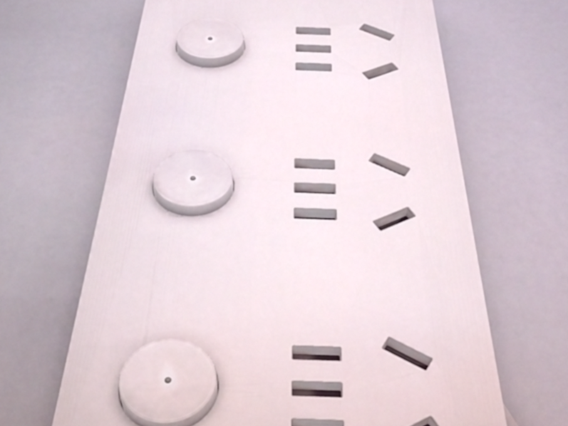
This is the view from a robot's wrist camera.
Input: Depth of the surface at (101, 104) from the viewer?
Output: Roughly 0.215 m.
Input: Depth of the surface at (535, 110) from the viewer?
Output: Roughly 0.219 m.
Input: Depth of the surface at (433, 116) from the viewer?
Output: Roughly 0.169 m.
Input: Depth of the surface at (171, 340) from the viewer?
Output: Roughly 0.128 m.
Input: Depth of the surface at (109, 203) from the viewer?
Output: Roughly 0.150 m.
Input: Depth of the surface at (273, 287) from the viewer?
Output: Roughly 0.138 m.
